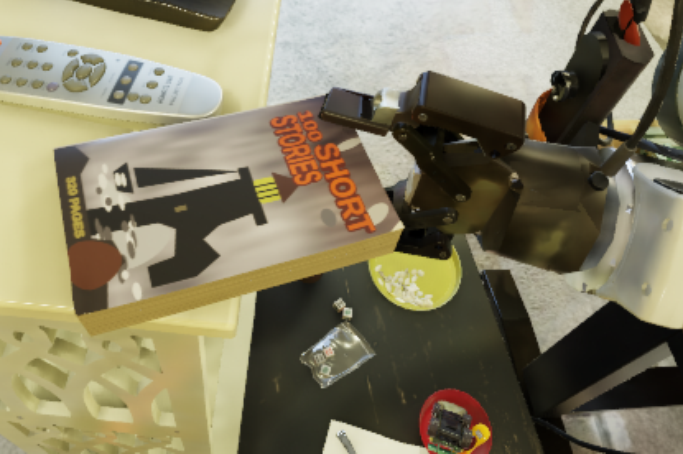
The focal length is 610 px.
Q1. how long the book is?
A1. 171 millimeters

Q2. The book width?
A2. 107 millimeters

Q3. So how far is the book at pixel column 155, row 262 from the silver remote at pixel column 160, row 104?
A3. 106 millimeters

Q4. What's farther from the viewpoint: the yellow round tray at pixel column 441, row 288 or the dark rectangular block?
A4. the yellow round tray

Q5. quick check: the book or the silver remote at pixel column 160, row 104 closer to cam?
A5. the book

